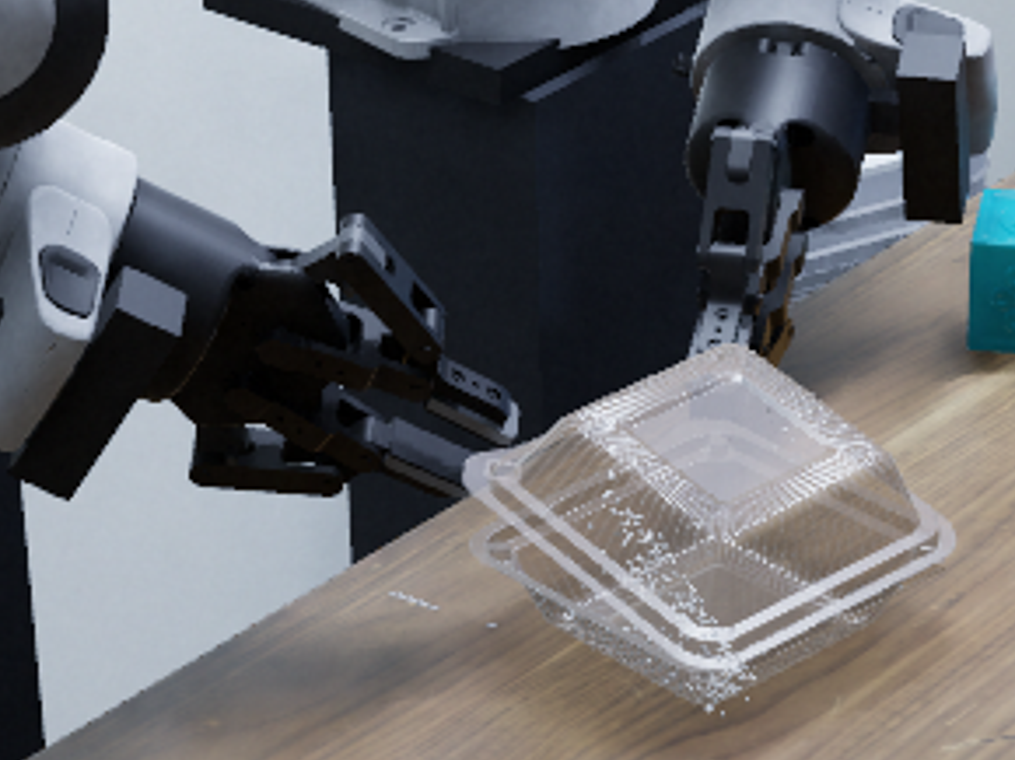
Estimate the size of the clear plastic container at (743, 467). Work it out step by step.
True size ≈ 14.4 cm
Edges: (539, 612), (864, 433)
Size in pixels = √((864 − 539)² + (612 − 433)²) = 371 px
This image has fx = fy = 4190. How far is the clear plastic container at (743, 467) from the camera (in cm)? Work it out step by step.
Distance from the camera = focal length × true size / size in pixels = 4190 × 14.4 / 371 = 162.6 cm
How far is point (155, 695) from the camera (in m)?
1.606
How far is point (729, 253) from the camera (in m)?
1.703
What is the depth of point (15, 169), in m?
1.512
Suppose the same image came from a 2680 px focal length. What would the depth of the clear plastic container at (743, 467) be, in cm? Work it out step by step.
Distance from the camera = focal length × true size / size in pixels = 2680 × 14.4 / 371 = 104.0 cm
